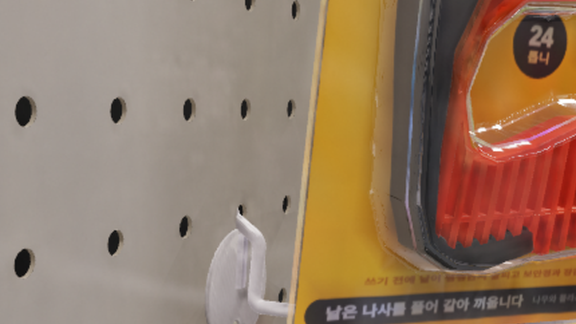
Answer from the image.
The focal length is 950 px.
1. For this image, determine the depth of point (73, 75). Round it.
19 cm.
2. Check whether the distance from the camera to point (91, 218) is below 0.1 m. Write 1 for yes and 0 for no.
0
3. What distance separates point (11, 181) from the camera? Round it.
18 cm.
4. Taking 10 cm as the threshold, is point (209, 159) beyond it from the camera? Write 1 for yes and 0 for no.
1
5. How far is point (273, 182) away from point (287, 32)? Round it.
4 cm.
